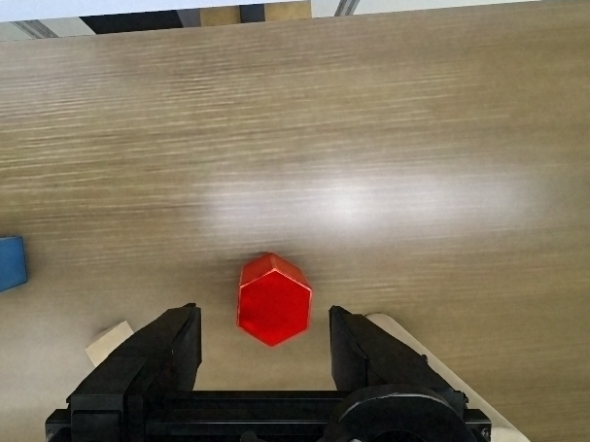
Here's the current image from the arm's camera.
How should I move — left/right, up/down — so the gripper aims at the spot at pixel column 83, row 64?
The planar move that aligns the end effector with the spot at pixel column 83, row 64 is 0.11 m to the left and 0.14 m up.
How should I move — left/right, up/down — so the gripper aims at the spot at pixel column 318, row 70?
The planar move that aligns the end effector with the spot at pixel column 318, row 70 is 0.03 m to the right and 0.13 m up.
How should I move — left/right, up/down — so the gripper aims at the spot at pixel column 304, row 386?
The planar move that aligns the end effector with the spot at pixel column 304, row 386 is 0.03 m to the right and 0.07 m down.
how far the red hexagonal block at column 280, row 311 from gripper fingers
The straight-line distance between the gripper tips and the red hexagonal block at column 280, row 311 is 0.03 m.
What is the forward (approach-axis) distance from the jaw tips to the spot at pixel column 318, row 70?
Moving straight along its axis, the tool tip reaches the level of the spot at pixel column 318, row 70 after 0.07 m.
How far is the spot at pixel column 83, row 64 beyond where the jaws currently end, along the gripper axis?
In the gripper's forward direction, the gap from the tips to the spot at pixel column 83, row 64 measures 0.07 m.
